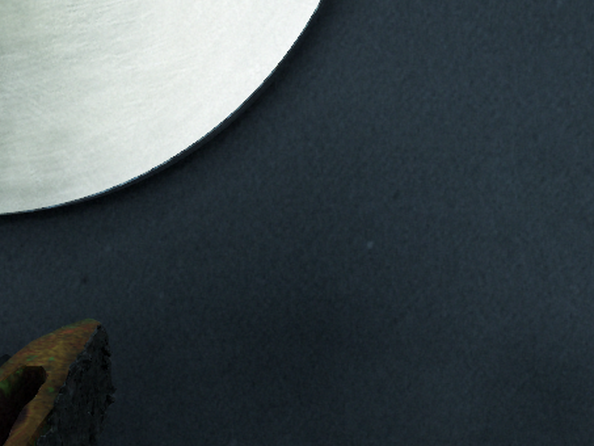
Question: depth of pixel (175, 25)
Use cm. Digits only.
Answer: 13.5

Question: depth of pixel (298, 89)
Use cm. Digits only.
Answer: 14.2

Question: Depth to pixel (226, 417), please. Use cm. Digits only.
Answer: 14.6

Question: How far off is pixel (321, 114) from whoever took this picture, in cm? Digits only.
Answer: 14.2

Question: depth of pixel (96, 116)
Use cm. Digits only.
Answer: 13.6

